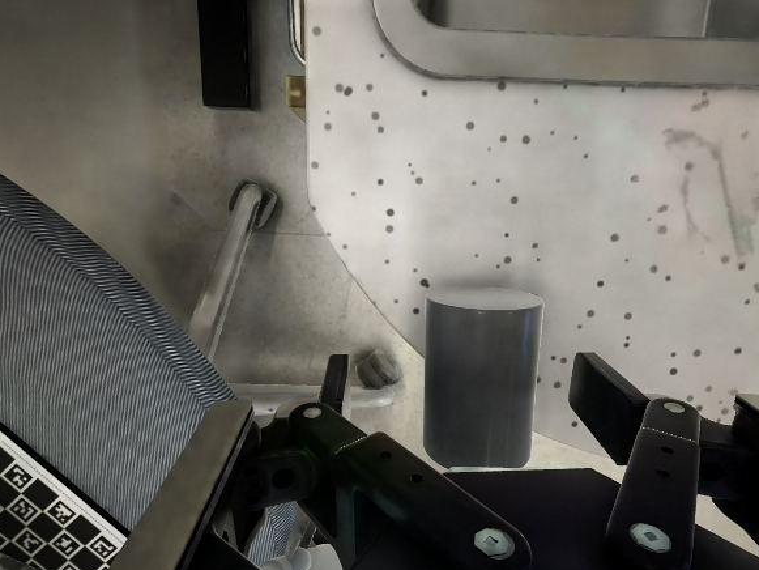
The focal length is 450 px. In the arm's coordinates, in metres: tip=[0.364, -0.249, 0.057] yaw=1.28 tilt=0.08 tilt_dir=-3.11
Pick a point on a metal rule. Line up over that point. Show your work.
Metal rule: pixel (3, 562)
Going straight down, the gripper lands at: (449, 345)
Error right in the picture ~ -0.319 m
Error up in the picture ~ -0.209 m
Picture right, in the arm's axes = (cos(yaw), sin(yaw)) = (cos(1.28), sin(1.28)) = (0.287, 0.958)
Picture up, in the arm's axes = (-sin(yaw), cos(yaw)) = (-0.958, 0.287)
Move = error right * picture right + error up * picture up = -0.319 * (0.287, 0.958) + (-0.209) * (-0.958, 0.287) = (0.109, -0.366) m
Target = tip + move = (0.364, -0.249) + (0.109, -0.366) = (0.473, -0.615) m
Distance to move = sqrt(0.109**2 + (-0.366)**2) = 0.382 m
Already lined up (within 0.02 m)? 0.382 >= 0.02, so no
